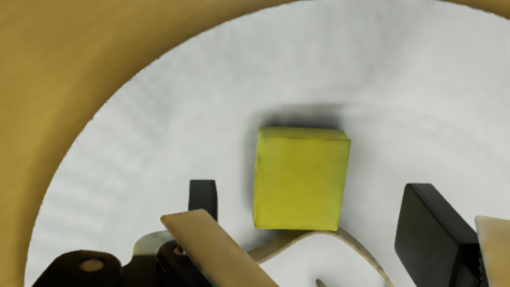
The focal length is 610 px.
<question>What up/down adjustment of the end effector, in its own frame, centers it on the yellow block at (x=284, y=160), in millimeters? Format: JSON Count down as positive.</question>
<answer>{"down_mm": -5}</answer>
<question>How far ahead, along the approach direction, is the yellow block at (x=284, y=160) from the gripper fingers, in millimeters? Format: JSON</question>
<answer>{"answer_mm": 25}</answer>
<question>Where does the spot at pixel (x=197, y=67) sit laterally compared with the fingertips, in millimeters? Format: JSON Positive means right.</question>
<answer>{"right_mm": -29}</answer>
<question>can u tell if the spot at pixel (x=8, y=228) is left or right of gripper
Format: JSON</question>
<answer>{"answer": "left"}</answer>
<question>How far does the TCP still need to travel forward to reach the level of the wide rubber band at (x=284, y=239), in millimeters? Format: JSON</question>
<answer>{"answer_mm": 28}</answer>
